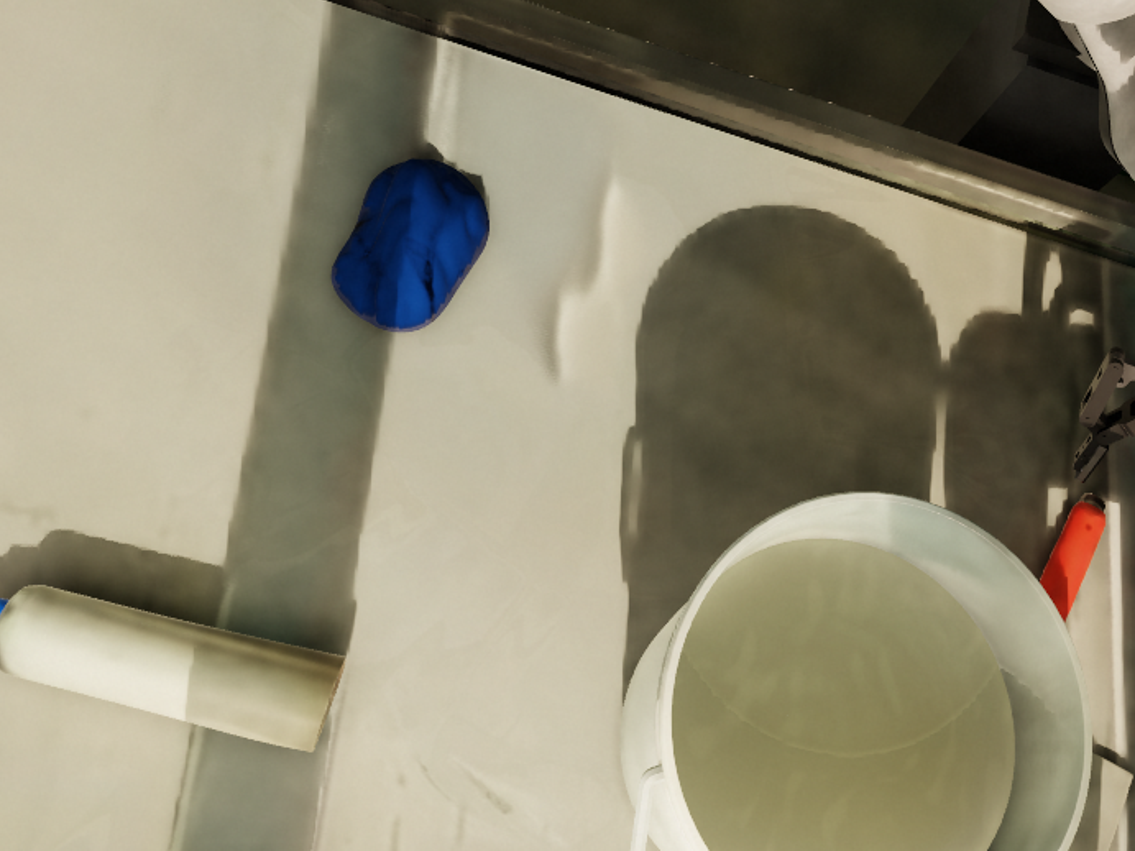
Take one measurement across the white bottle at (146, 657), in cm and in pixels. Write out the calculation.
True size ≈ 5.9 cm
Edge pixels: (135, 707), (157, 614)
Apparent size = sqrt((157 - 135)^2 + (707 - 614)^2) = 96 px
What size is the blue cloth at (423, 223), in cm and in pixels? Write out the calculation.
True size ≈ 14.2 cm
Edge pixels: (373, 324), (451, 167)
Apparent size = sqrt((451 - 373)^2 + (324 - 167)^2) = 175 px
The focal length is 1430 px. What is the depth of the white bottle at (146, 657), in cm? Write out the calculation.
Distance from the camera = focal length * true size / apparent size = 1430 * 5.9 / 96 = 87.9 cm
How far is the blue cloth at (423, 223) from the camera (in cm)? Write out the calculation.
Distance from the camera = focal length * true size / apparent size = 1430 * 14.2 / 175 = 116.0 cm
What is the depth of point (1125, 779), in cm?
106.7
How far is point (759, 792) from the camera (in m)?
0.853
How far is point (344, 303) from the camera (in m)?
1.085
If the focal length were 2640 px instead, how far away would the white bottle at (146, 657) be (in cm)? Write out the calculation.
Distance from the camera = focal length * true size / apparent size = 2640 * 5.9 / 96 = 162.3 cm
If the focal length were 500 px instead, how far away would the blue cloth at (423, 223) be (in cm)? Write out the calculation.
Distance from the camera = focal length * true size / apparent size = 500 * 14.2 / 175 = 40.6 cm
